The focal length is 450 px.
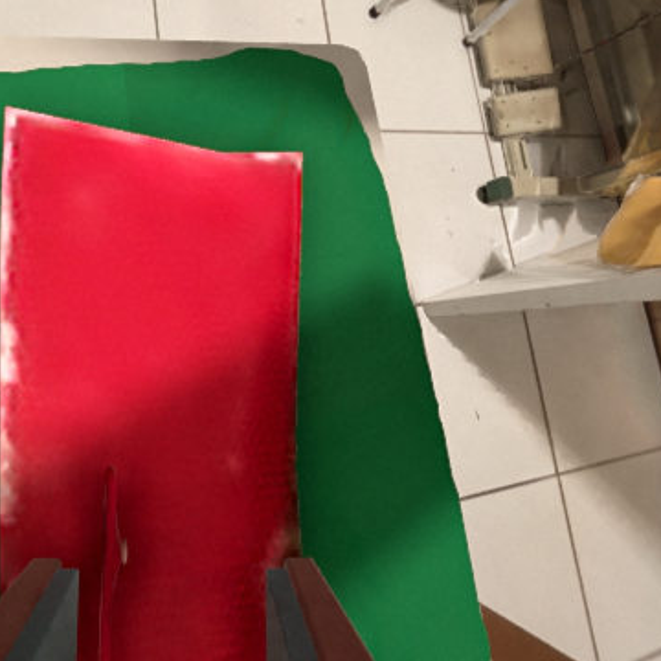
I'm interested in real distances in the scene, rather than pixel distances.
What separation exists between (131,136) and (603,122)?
1.834 metres

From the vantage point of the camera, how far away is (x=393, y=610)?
0.131m

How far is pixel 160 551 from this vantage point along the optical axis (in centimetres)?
9.2

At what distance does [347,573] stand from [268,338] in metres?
0.060

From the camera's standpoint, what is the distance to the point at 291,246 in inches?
4.44

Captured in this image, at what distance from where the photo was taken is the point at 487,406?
132.4 centimetres

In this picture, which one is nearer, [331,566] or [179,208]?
[179,208]

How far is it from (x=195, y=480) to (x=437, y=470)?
6.9 centimetres

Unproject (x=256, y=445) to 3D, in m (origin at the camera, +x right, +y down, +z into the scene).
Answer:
(-0.020, 0.024, 0.105)

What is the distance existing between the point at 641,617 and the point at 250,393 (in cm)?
171.9

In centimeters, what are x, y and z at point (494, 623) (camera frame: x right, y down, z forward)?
(19.7, 41.3, 84.0)

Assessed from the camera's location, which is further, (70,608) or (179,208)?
(179,208)

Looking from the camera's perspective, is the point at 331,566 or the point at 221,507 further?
the point at 331,566

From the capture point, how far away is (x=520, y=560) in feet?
4.404

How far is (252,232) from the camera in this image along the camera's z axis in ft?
0.352

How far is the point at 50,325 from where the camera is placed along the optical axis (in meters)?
0.082

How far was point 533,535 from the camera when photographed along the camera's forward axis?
1369 millimetres
